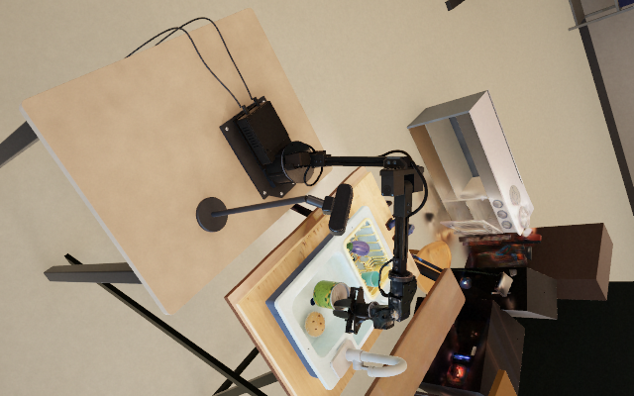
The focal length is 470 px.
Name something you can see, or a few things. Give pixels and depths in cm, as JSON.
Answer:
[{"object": "orange-brown cookie", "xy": [313, 323], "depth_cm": 109.3}, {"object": "grey faucet", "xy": [394, 367], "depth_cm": 95.3}, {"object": "purple eggplant", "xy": [359, 248], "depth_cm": 120.7}, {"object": "open rectangular box", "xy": [469, 120], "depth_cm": 265.1}, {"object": "yellow dish rack", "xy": [372, 294], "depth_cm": 119.9}, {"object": "green can", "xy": [322, 294], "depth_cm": 106.4}]

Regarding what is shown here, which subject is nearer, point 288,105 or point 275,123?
point 275,123

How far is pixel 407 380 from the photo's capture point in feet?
4.087

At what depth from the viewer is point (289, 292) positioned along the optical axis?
101.4cm

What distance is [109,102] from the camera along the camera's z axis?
2.923 ft

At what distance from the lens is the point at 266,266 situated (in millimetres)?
1098

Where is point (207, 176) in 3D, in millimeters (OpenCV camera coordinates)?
(-238, -46, 1022)

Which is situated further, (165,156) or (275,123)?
(275,123)

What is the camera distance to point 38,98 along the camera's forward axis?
80.6cm

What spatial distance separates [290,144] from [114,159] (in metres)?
0.378

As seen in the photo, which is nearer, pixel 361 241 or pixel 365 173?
pixel 361 241

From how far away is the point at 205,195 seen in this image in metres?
1.013

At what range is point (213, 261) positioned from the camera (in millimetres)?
1008

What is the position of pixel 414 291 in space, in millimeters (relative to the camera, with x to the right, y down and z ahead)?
(195, 187, 941)

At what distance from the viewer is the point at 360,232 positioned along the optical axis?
4.133 ft

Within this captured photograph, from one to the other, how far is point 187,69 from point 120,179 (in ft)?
0.954

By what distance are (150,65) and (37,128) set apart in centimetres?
25.7

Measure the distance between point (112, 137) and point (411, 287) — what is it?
645mm
